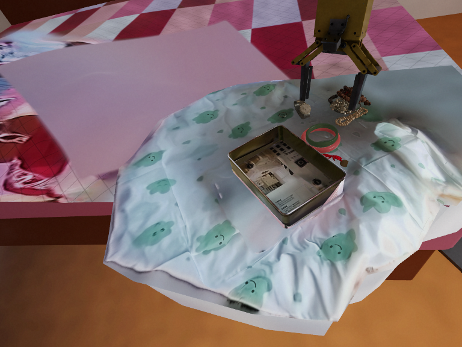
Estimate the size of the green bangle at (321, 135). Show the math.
True size ≈ 6.8 cm
Endpoints: (305, 135), (337, 135)
Apparent size = 337 - 305 = 32 px
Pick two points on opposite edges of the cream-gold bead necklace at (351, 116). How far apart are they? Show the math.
True size ≈ 8.8 cm
Endpoints: (335, 124), (367, 110)
Apparent size = √((367 - 335)² + (124 - 110)²) = 35 px
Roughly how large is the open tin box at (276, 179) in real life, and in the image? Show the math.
True size ≈ 15.7 cm
Endpoints: (256, 198), (313, 147)
Apparent size = √((313 - 256)² + (198 - 147)²) = 76 px
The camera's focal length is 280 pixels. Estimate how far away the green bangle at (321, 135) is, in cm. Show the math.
Depth = focal length × true size / apparent size = 280 × 6.8 / 32 = 59.5 cm
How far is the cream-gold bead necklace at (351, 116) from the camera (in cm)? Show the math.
Depth = focal length × true size / apparent size = 280 × 8.8 / 35 = 70.4 cm
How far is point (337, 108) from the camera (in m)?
0.672
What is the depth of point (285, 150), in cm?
64.0
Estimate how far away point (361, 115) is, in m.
0.664
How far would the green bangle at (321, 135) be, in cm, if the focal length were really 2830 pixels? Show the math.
Depth = focal length × true size / apparent size = 2830 × 6.8 / 32 = 601.4 cm
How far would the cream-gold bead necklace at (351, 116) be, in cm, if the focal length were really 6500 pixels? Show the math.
Depth = focal length × true size / apparent size = 6500 × 8.8 / 35 = 1634.3 cm
